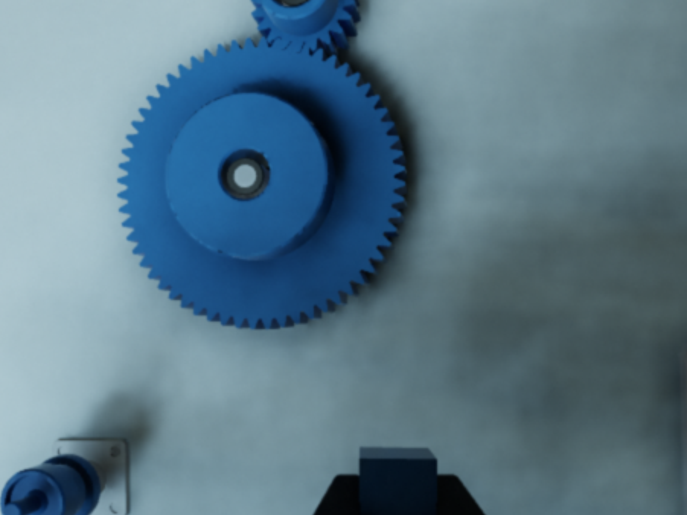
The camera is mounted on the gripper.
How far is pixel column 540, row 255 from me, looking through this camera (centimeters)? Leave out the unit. 17.5
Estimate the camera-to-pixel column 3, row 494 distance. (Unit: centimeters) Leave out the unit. 16.1
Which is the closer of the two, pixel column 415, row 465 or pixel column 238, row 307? pixel column 415, row 465
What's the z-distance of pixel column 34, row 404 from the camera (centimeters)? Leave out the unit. 18.9
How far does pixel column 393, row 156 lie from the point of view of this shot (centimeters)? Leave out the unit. 17.1
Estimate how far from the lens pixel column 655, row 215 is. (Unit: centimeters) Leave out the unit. 17.2
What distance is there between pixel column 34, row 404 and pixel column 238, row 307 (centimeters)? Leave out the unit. 5.6
